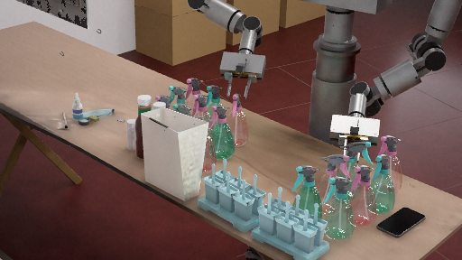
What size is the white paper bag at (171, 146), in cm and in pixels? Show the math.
Actual span: about 24.8 cm
Edge pixels: (165, 191), (176, 111)
Apparent span = sqrt((176 - 165)^2 + (191 - 111)^2) = 81 px
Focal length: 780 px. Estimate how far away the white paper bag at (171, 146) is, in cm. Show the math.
Depth = focal length * actual span / apparent span = 780 * 24.8 / 81 = 238.8 cm
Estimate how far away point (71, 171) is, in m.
3.858
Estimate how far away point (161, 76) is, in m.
3.241
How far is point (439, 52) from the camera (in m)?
2.464
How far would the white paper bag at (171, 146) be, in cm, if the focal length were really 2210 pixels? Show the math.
Depth = focal length * actual span / apparent span = 2210 * 24.8 / 81 = 676.6 cm
